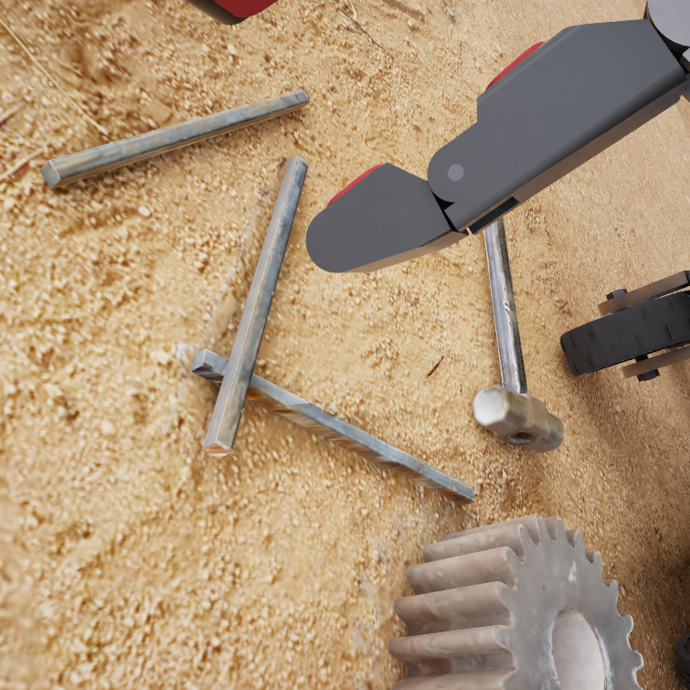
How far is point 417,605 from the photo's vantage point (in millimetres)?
450

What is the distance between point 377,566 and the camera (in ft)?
1.524

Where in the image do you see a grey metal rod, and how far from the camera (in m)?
[238,386], 0.399 m

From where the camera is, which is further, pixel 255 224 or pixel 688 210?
pixel 688 210

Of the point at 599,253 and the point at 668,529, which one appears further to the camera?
the point at 599,253

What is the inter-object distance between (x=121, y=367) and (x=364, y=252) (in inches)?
6.48

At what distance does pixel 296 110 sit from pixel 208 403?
0.270 meters

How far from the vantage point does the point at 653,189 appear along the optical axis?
1.272m

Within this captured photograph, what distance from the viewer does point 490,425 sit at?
0.590 m

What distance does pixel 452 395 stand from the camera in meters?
0.594

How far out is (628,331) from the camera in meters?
0.675

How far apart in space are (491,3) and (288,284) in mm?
671

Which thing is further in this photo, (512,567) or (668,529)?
(668,529)

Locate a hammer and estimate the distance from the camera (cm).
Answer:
[510,399], 58.6 cm

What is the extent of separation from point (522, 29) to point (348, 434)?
0.790 meters

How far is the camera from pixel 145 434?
0.375m

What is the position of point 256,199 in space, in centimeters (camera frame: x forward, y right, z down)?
(50.0, -6.1, -10.0)

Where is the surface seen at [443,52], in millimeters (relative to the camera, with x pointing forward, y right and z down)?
(807, 109, -323)

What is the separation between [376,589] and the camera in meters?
0.457
